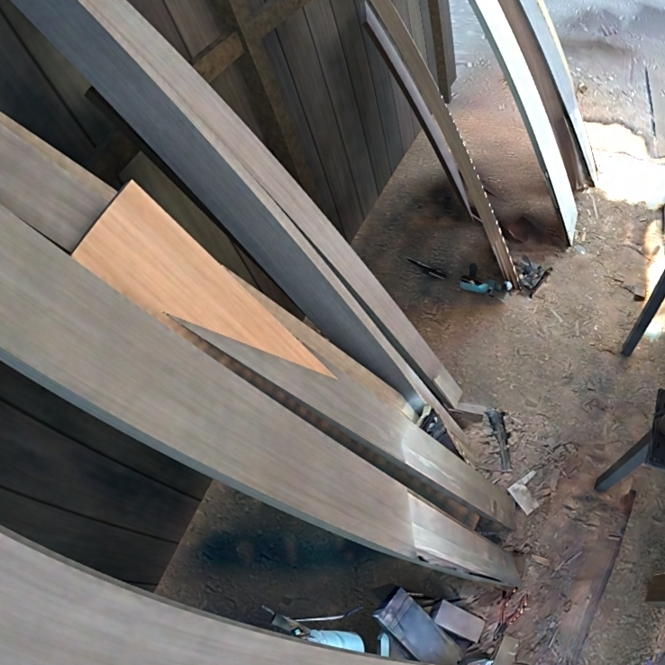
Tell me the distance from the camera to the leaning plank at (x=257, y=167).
1028 mm
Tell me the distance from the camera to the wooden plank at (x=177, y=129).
829 mm
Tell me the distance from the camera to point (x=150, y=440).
585 mm
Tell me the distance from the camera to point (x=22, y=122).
804 mm
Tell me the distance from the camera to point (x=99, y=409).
517 mm
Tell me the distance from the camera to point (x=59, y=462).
1122 mm
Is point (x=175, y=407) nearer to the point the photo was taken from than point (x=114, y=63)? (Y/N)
Y
